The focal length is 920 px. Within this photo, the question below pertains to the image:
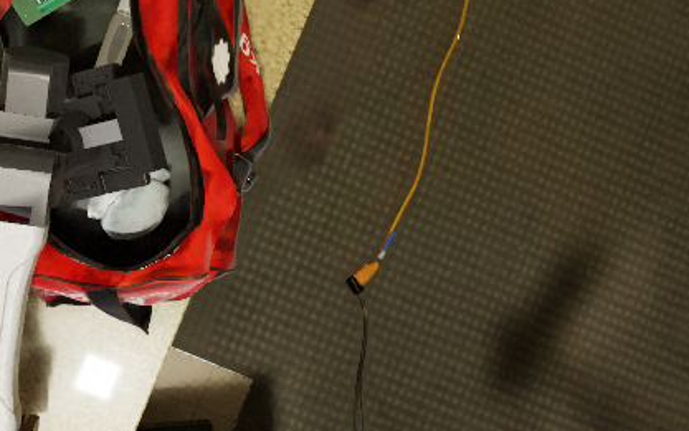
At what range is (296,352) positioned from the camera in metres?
1.974

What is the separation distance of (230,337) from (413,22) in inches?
31.31

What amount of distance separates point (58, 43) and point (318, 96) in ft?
3.285

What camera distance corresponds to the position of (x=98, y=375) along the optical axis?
1.047 metres

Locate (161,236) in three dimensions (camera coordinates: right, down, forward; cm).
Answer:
(-21.4, 2.5, 106.1)

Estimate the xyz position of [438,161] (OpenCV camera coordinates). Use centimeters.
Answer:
(20.3, -11.9, 206.4)

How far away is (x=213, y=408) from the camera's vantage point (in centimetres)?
192.8

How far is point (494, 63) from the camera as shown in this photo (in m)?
2.102

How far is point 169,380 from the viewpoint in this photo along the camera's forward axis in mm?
1908

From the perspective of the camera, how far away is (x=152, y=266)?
2.799 feet

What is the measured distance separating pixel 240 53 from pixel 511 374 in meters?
1.293

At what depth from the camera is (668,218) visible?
2.188 metres

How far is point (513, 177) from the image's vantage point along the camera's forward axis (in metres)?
2.103

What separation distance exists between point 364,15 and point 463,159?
1.254 ft

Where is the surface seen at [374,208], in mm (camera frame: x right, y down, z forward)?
(62, -14, 2026)

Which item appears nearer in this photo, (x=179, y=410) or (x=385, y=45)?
(x=179, y=410)

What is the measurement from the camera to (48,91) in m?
0.765

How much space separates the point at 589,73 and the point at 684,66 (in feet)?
0.761

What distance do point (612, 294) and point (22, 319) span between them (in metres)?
1.644
